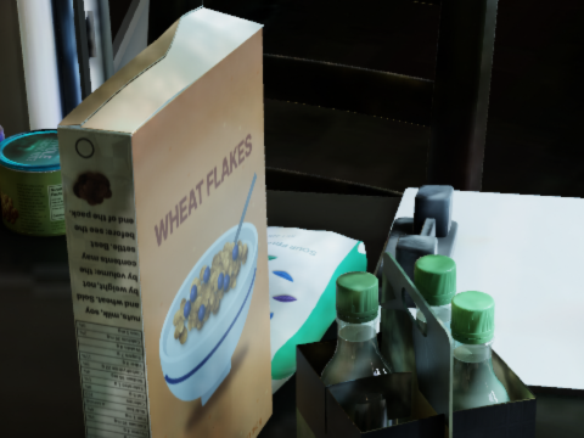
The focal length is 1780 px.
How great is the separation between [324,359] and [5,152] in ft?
1.66

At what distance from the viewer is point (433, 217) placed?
1.43m

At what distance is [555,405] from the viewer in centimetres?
123.6

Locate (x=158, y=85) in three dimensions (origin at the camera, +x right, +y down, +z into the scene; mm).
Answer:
(-74, -74, 996)

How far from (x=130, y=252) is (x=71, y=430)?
0.28 metres

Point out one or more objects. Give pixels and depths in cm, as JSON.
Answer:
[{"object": "orange box", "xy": [161, 161], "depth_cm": 99.2}, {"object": "chair", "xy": [450, 118], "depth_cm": 185.0}]

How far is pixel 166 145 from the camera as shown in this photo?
995 millimetres

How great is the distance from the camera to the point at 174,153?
1008 millimetres

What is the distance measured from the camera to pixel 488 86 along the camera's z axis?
1856 mm

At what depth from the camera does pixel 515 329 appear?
52.12 inches

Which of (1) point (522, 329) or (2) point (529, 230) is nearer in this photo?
(1) point (522, 329)

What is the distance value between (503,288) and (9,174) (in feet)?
1.40

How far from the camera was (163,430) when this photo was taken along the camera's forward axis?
41.09 inches

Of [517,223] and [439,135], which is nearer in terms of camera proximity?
[517,223]

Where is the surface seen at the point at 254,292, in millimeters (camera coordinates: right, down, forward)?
(-24, 48, 1167)

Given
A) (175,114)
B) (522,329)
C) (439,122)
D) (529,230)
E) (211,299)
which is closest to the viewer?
(175,114)

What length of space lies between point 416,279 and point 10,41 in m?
2.25

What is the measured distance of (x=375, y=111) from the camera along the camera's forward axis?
191.6cm
